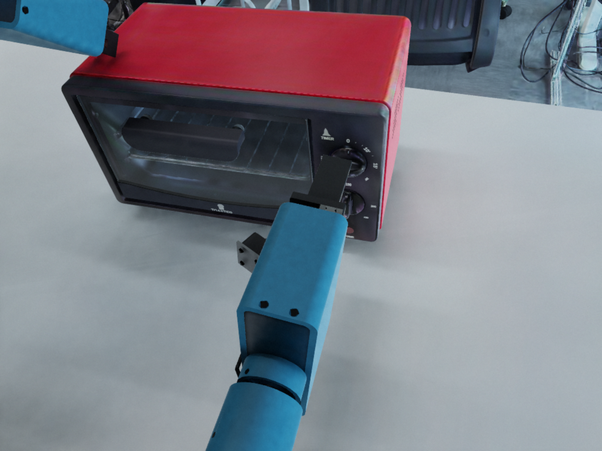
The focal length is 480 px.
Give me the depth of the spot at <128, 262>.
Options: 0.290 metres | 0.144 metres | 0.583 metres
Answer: 0.583 metres
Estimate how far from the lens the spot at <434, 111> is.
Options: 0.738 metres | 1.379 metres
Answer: 0.738 metres
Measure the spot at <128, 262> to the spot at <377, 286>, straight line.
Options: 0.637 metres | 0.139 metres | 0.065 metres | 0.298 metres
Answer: 0.298 metres
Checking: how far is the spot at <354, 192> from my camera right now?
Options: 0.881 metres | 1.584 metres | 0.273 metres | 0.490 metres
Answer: 0.490 metres
